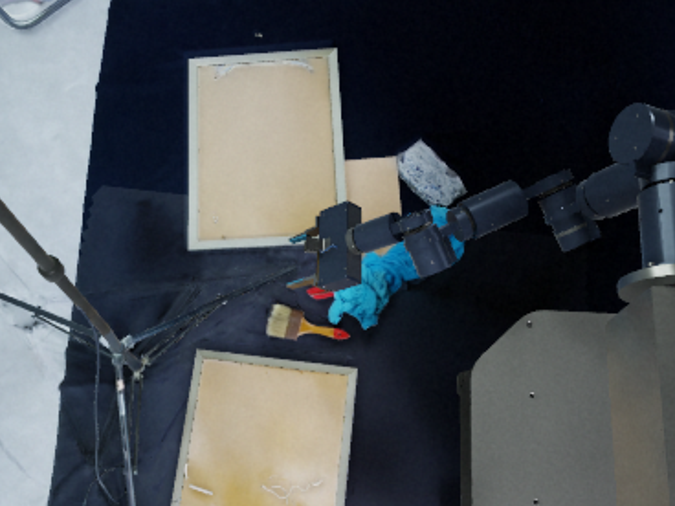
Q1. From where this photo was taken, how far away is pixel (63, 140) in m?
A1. 2.29 m

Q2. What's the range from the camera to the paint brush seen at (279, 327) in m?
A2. 2.11 m

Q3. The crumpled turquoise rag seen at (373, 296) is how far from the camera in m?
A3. 2.12 m

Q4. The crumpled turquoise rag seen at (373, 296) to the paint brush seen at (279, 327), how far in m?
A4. 0.24 m

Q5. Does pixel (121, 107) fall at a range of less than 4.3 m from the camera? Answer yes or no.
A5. yes

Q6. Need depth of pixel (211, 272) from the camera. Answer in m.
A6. 2.17 m

